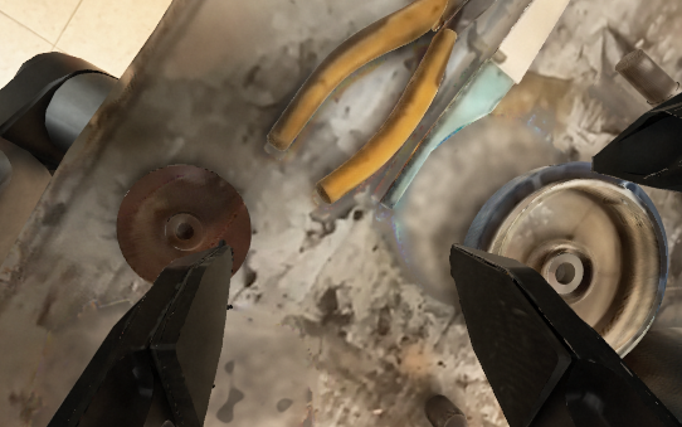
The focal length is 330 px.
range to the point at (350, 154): 0.167 m
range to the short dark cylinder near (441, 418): 0.170 m
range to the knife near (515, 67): 0.185 m
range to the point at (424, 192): 0.179 m
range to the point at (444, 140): 0.173 m
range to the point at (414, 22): 0.157 m
